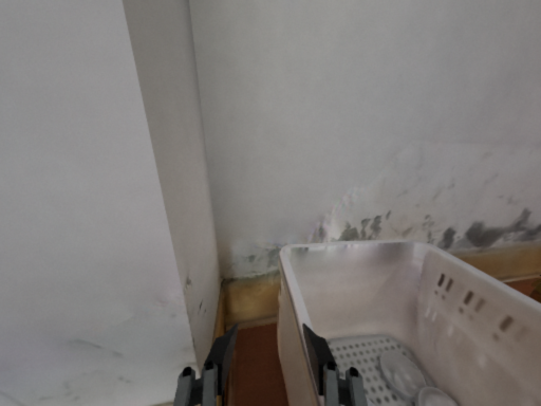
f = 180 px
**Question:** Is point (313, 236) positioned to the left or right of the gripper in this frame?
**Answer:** right

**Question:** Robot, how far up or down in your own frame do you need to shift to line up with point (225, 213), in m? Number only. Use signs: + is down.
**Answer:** -0.12

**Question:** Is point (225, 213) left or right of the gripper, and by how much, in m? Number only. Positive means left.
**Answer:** 0.11

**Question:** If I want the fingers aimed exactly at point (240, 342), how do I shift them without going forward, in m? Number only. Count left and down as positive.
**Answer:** (0.08, 0.23)

